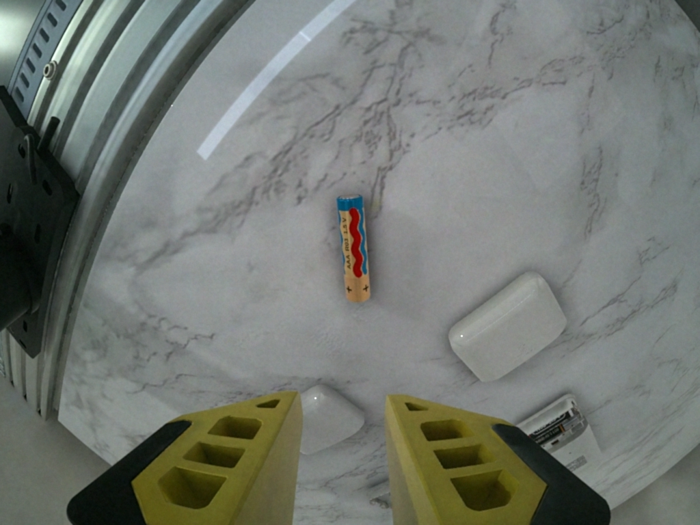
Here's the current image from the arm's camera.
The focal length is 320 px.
(1) How far does the spot at pixel (469, 203) sit to either side of the jaws?
Solution: Best guess: 0.050 metres to the right.
(2) How far sideways must you move the gripper to be aligned with the spot at pixel (640, 375)?
Solution: 0.218 metres to the right to line up with the spot at pixel (640, 375).
(3) Looking at this photo, what's the depth of the spot at pixel (469, 203)?
Solution: Estimated at 0.123 metres.
(4) Relative to the gripper, how far over to the left or right is the spot at pixel (405, 377)?
Solution: Around 0.031 metres to the right.
(5) Estimate depth: the spot at pixel (640, 375).
Solution: The camera is 0.157 metres from the spot at pixel (640, 375).
(6) What is the depth gap between the gripper fingertips and the spot at pixel (405, 377), along the approach direction only?
Solution: Something like 0.056 metres.
